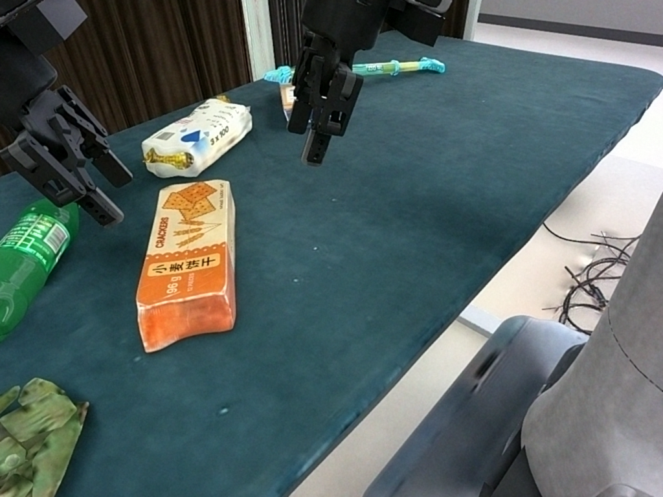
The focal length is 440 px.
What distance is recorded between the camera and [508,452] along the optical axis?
0.337 m

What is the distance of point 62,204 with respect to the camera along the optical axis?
14.46 inches

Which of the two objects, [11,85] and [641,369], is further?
[11,85]

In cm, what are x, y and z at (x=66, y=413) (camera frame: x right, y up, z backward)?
(-20.0, -12.5, -33.2)

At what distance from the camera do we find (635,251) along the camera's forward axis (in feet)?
0.720

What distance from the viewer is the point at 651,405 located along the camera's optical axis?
0.693 feet

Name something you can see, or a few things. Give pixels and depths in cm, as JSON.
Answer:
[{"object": "cracker box", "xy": [201, 259], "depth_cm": 45.8}]

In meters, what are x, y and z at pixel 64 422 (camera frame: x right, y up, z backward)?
(-0.197, -0.128, -0.325)

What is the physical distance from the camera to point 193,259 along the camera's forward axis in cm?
45.9

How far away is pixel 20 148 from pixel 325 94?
0.261 meters

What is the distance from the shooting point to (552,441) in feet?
0.948

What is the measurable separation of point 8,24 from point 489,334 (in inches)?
50.61

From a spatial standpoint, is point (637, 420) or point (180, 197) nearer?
point (637, 420)

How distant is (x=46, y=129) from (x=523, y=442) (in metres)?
0.450

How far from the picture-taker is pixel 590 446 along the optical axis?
24.9 centimetres

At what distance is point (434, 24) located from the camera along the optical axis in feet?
1.304

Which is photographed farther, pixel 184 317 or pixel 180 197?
pixel 180 197

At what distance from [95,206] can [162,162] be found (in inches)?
10.64
